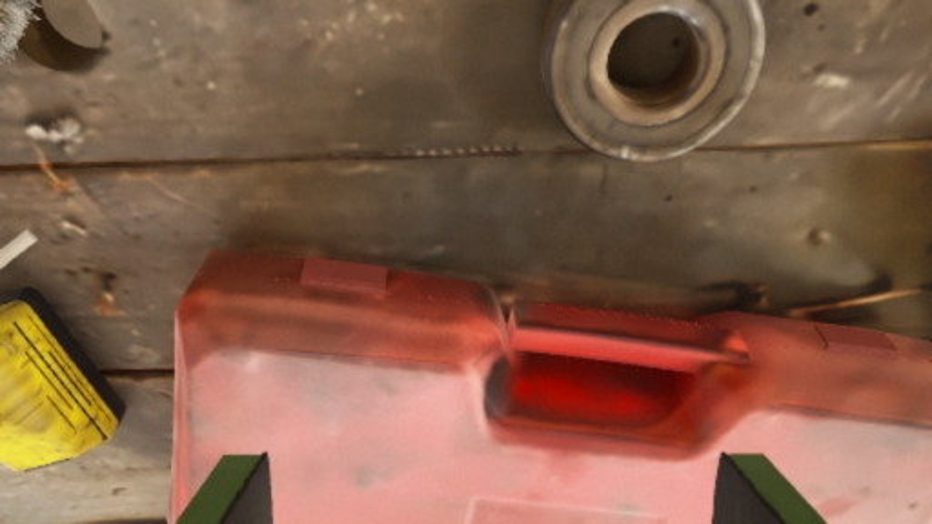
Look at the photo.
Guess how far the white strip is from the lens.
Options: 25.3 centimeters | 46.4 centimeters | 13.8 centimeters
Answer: 46.4 centimeters
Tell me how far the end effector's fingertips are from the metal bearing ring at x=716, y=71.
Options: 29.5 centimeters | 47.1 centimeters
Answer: 29.5 centimeters
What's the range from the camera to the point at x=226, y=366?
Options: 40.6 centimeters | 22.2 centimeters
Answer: 40.6 centimeters
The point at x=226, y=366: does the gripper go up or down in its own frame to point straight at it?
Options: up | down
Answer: down
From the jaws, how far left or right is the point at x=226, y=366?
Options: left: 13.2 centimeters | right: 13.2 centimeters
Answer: left: 13.2 centimeters
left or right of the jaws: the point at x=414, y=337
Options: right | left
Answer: left
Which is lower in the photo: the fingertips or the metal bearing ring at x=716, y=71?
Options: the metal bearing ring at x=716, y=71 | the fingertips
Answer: the fingertips
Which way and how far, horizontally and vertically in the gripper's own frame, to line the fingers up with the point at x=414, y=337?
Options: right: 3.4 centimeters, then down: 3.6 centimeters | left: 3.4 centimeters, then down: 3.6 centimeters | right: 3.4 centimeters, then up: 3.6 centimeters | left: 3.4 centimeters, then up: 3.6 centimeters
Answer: left: 3.4 centimeters, then down: 3.6 centimeters
